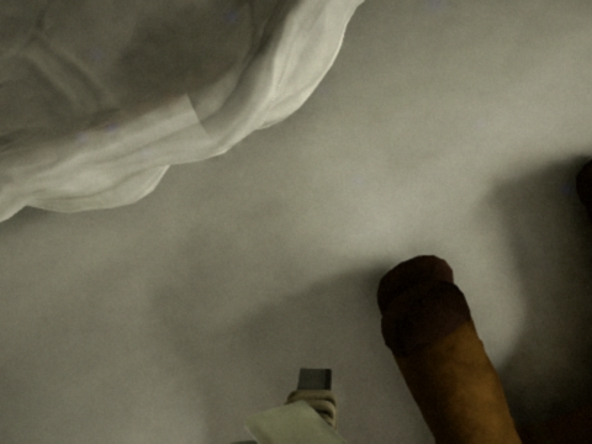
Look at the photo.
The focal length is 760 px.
Q1. Given 60 cm, is the spot at (x=175, y=200) nearer the camera than that?
A1. Yes.

Q2. Estimate how far the spot at (x=170, y=223) lies from the spot at (x=343, y=332) in the physical scene. Measure in centimeters. No need to be exact.
A2. Approximately 7 cm.

Q3. I need to know: is the spot at (x=170, y=223) over 60 cm from the camera?
A3. No.

